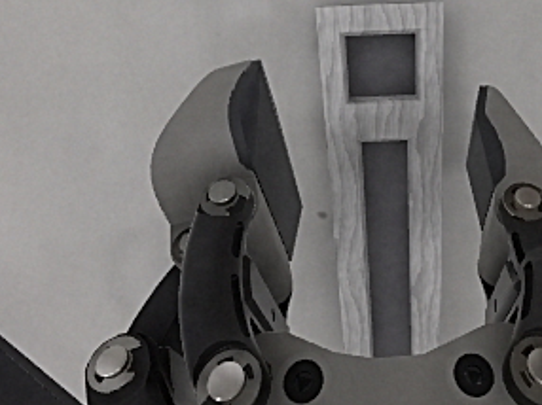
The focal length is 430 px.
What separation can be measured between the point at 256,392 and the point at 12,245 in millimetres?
199

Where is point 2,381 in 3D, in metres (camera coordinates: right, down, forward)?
(-0.537, 0.370, 1.189)

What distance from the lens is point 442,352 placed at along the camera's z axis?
2.61 inches

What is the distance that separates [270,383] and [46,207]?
178 millimetres

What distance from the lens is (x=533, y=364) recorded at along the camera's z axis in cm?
5.6

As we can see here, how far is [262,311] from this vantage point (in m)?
0.086

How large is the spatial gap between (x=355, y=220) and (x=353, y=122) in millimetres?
40

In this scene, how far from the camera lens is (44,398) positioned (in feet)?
3.908

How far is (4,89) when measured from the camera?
7.81 inches

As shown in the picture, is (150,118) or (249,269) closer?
(249,269)

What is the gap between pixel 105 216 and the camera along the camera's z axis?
21.6 centimetres

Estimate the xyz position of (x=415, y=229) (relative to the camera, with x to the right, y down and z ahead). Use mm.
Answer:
(59, 10, 162)

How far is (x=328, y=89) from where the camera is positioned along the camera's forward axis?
146 millimetres

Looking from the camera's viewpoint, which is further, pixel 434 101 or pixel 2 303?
pixel 2 303

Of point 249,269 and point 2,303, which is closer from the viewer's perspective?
point 249,269

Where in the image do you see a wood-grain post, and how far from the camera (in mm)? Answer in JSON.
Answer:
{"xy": [397, 167], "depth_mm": 156}

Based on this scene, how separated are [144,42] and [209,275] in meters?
0.128

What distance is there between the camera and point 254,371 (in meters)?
0.068
